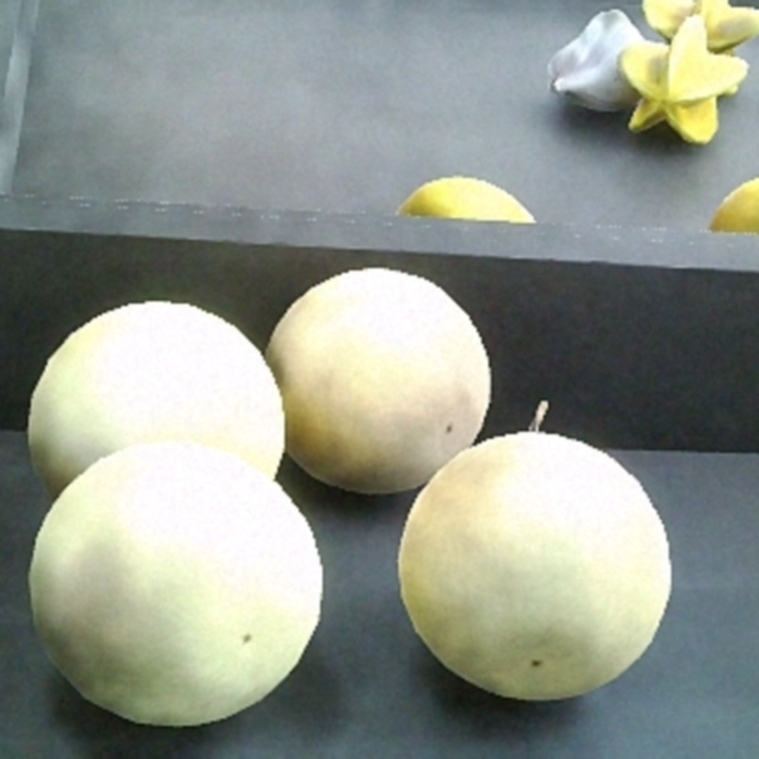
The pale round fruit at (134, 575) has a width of 69 mm.
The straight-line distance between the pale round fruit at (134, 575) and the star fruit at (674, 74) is 632 mm.
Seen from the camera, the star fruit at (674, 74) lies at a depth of 972 mm.
